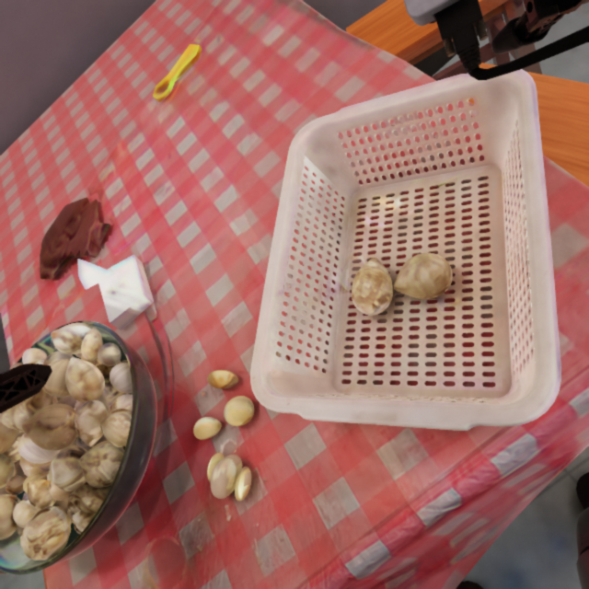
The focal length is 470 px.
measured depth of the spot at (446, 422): 12.2in
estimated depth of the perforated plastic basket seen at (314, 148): 19.7in
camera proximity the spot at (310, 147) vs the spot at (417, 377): the spot at (417, 377)
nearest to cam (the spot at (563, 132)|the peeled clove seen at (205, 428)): the peeled clove seen at (205, 428)
